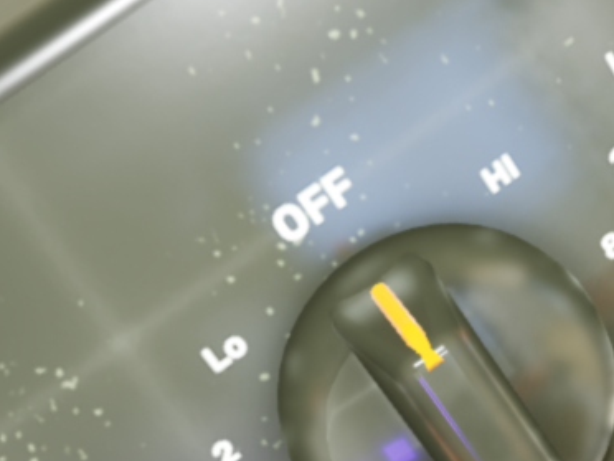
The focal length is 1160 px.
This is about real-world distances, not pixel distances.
Query: how far the point at (489, 101) from the point at (182, 230)
Result: Close to 0.048 m.
Query: Checking: how far is the point at (162, 42) from the point at (45, 200)?
Result: About 0.027 m, straight-line.
Query: Calculate the distance from the point at (37, 128) to the point at (405, 20).
Result: approx 0.053 m
Query: Is the point at (405, 20) more distant from the camera than 0.079 m?
Result: Yes
Query: is the camera less than 0.066 m away from the point at (37, 128)
Result: No
Query: Camera distance of the point at (182, 230)?
Result: 0.165 m.
Query: The point at (162, 42) — depth?
Result: Roughly 0.161 m.
